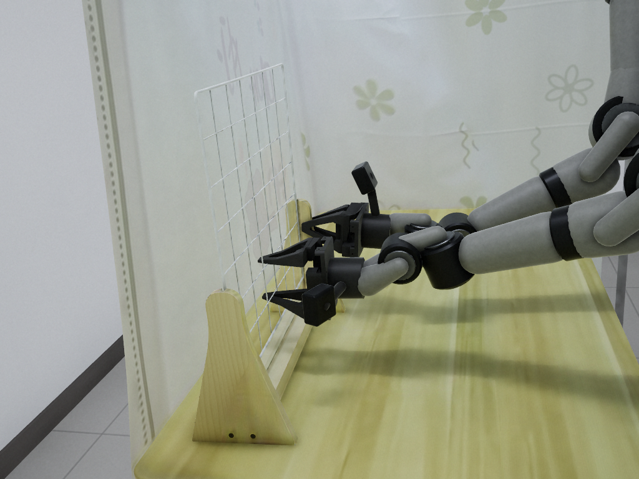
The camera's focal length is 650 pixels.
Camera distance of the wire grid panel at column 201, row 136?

About 671 mm.

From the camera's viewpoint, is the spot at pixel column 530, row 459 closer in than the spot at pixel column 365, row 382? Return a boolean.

True

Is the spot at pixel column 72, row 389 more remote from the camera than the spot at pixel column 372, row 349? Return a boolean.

True

